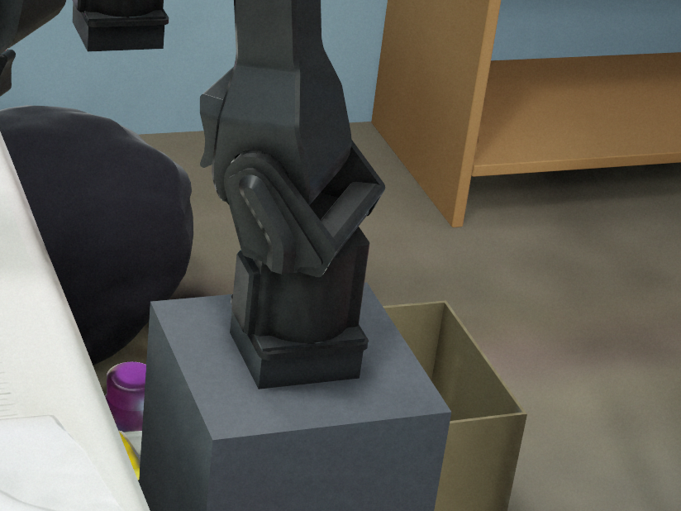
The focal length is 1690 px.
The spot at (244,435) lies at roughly 91 cm from the camera.
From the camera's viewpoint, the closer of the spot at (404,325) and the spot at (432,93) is the spot at (404,325).
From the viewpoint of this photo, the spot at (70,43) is 271 cm away.
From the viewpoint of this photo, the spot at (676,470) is 219 cm away.
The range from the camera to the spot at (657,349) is 244 cm.
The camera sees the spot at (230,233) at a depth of 259 cm.
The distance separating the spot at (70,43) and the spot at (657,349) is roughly 105 cm.
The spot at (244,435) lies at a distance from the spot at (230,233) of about 168 cm.
